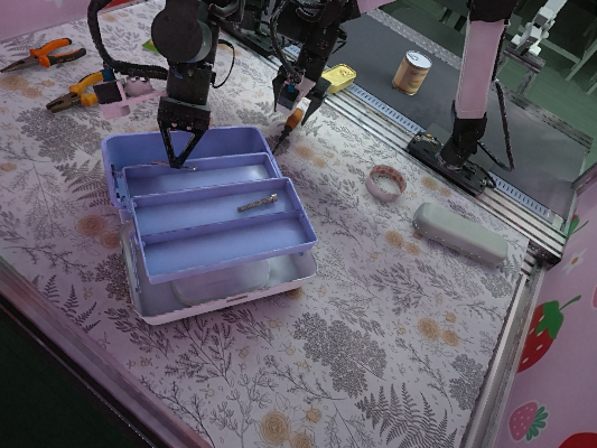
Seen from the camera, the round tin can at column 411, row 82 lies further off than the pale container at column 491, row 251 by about 11 in.
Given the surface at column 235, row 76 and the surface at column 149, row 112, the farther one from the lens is the surface at column 235, row 76.
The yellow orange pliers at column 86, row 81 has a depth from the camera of 31 in.
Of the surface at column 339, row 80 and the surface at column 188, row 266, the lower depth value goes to the surface at column 188, row 266.
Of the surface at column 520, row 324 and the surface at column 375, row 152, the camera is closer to the surface at column 520, row 324.
